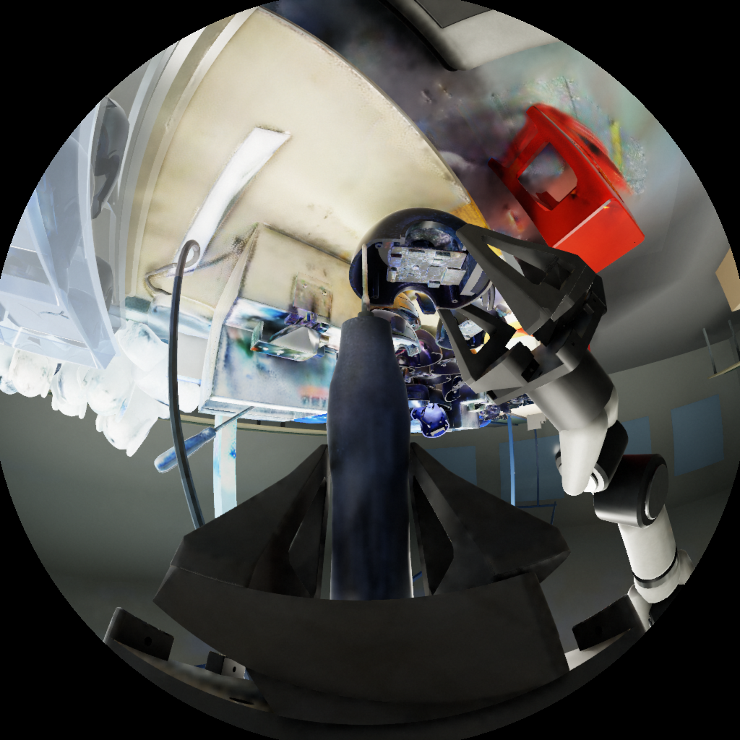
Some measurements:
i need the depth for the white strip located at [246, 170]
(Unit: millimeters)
135 millimeters

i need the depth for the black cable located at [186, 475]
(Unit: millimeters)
84 millimeters

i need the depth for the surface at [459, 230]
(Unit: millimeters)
138 millimeters

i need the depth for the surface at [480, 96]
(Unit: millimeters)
440 millimeters

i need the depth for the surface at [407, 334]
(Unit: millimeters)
267 millimeters

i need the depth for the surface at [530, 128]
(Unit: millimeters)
507 millimeters

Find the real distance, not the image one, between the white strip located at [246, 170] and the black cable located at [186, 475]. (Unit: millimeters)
193 millimeters

